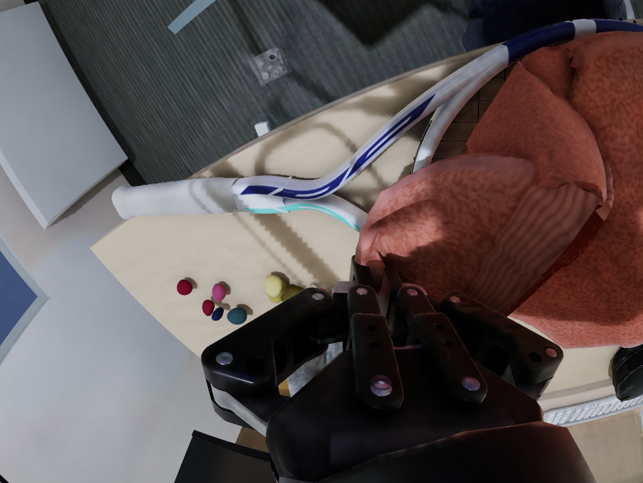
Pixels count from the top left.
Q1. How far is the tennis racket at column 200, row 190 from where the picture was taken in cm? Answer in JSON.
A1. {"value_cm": 26.4}

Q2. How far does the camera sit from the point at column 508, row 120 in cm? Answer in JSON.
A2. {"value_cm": 11.5}

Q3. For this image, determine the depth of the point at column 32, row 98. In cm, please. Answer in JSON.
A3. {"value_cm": 77.3}

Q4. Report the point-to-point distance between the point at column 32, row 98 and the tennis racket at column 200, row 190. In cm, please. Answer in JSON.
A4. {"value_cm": 135.9}

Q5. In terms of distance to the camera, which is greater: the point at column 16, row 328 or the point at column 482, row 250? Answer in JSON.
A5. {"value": "point at column 16, row 328"}

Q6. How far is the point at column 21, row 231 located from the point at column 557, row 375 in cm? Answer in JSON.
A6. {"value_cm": 167.9}

